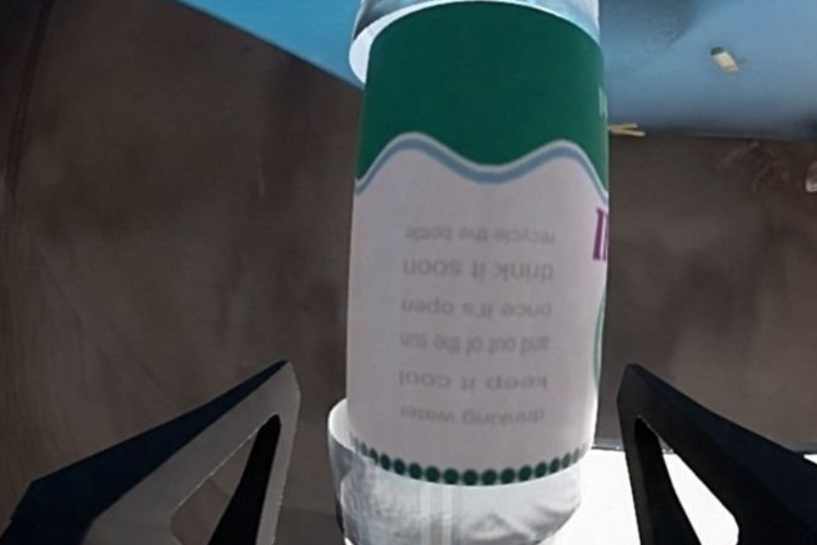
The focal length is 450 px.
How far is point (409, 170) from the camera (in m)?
0.078
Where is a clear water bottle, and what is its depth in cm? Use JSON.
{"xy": [484, 125], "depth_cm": 7.4}
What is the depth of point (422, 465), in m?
0.076
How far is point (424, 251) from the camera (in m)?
0.076
